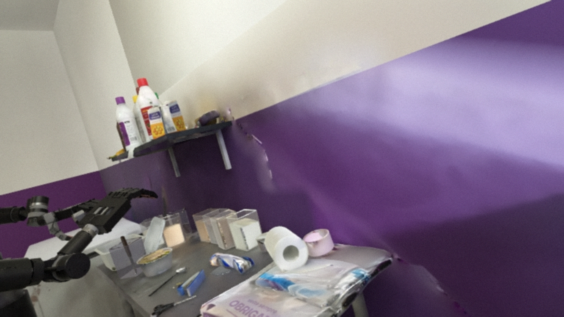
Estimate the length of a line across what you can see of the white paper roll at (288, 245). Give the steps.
Actual size ≈ 9.5 cm
Edges: (271, 257), (301, 238)
Size in the image = √((301 − 271)² + (257 − 238)²) = 36 px
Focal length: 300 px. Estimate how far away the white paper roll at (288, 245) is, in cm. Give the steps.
Depth = focal length × actual size ÷ size in the image = 300 × 9.5 ÷ 36 = 79.2 cm
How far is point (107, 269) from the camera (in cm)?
137.8
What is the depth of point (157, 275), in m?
1.141
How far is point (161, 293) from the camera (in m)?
0.971
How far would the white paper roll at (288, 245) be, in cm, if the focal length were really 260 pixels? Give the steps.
Depth = focal length × actual size ÷ size in the image = 260 × 9.5 ÷ 36 = 68.6 cm
